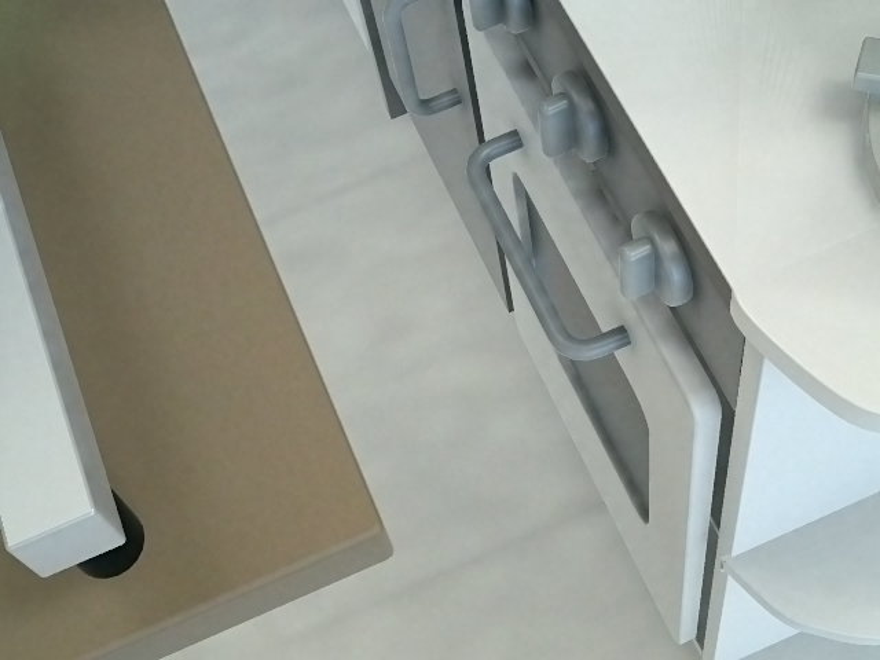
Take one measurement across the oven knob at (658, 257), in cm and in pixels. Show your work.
Actual span ~ 2.4 cm
Opposite edges: (618, 257), (686, 257)
Span in the image = 686 - 618 = 68 px
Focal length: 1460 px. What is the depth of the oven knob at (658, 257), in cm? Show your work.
Distance from the camera = focal length * actual span / span in the image = 1460 * 2.4 / 68 = 51.5 cm
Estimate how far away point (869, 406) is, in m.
0.44
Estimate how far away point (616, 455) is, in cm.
80.4
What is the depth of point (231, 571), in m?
0.34
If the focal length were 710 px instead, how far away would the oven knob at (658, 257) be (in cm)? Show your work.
Distance from the camera = focal length * actual span / span in the image = 710 * 2.4 / 68 = 25.1 cm
